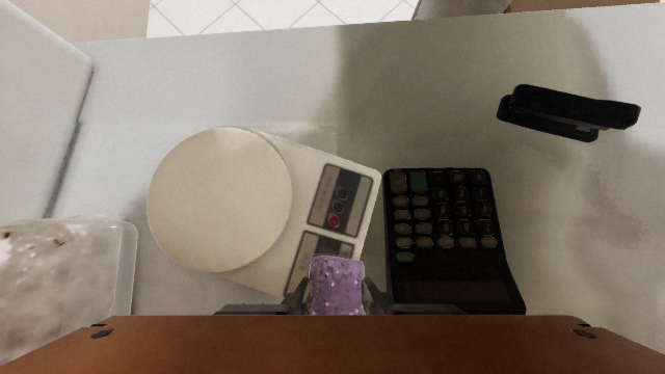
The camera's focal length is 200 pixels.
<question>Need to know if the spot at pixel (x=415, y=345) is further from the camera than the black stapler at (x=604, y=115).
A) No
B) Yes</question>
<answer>A</answer>
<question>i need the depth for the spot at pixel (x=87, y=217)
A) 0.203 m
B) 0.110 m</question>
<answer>A</answer>
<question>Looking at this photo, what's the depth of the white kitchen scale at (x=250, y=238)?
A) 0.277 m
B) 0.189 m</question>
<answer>B</answer>
